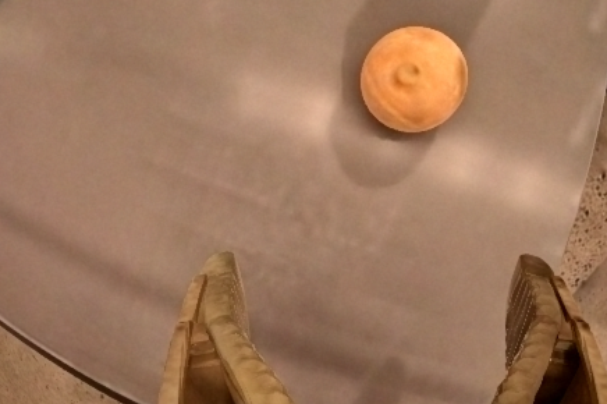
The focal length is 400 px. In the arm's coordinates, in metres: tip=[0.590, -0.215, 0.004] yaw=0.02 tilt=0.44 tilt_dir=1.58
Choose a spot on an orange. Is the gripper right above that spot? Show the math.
Orange: at (421, 63)
Spot straight below the gripper: (371, 241)
Offset right in the image ≈ 0.022 m
Offset up in the image ≈ 0.091 m
Image right, in the arm's axes = (cos(yaw), sin(yaw)) = (cos(0.02), sin(0.02)) = (1.000, 0.020)
Image up, in the arm's axes = (-sin(yaw), cos(yaw)) = (-0.020, 1.000)
Move = offset right · image right + offset up · image up = 0.022 · (1.000, 0.020) + 0.091 · (-0.020, 1.000) = (0.020, 0.091) m
New position = tip + move = (0.590, -0.215) + (0.020, 0.091) = (0.610, -0.124) m
Distance to move = √(0.020² + 0.091²) = 0.093 m
Lined up (within 0.02 m)? 0.093 ≥ 0.02, so no
